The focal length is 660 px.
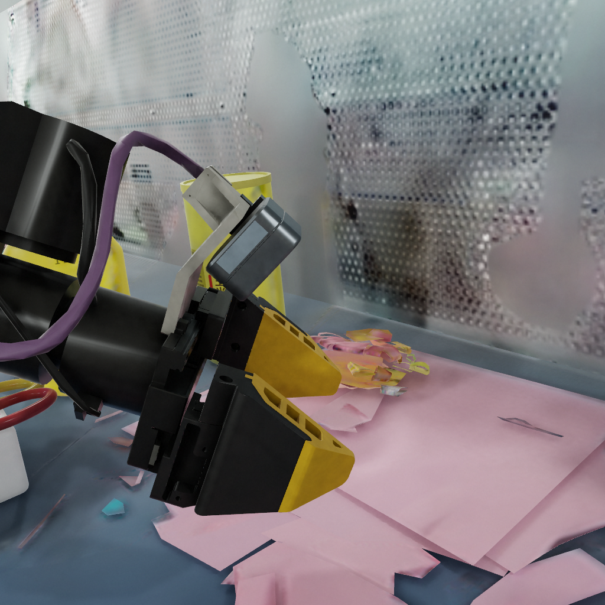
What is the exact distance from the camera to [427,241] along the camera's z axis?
680 millimetres

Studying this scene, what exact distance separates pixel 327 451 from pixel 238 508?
45mm

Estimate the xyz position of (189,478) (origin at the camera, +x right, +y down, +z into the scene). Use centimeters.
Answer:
(-5.0, 7.7, 29.0)

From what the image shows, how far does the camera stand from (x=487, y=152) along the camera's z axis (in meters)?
0.597

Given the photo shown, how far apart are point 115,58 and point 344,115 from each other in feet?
1.846

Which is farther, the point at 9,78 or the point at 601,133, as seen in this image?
the point at 9,78

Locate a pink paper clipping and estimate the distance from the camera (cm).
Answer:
(334,550), 37.3 cm

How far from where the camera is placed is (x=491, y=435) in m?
0.467

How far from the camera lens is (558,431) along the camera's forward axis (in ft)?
1.513

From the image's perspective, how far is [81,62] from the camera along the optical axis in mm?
1215

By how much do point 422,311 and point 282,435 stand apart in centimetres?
46.0

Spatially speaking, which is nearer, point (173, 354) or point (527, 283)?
point (173, 354)

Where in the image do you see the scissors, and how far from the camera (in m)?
[38, 407], 0.472 m

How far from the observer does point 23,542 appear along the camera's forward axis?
16.13 inches

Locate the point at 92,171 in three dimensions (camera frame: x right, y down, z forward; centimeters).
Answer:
(-9.4, -5.9, 29.6)

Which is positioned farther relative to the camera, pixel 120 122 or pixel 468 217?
pixel 120 122

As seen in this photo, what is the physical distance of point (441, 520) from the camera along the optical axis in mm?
381

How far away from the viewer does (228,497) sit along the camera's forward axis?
0.279m

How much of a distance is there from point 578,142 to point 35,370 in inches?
17.31
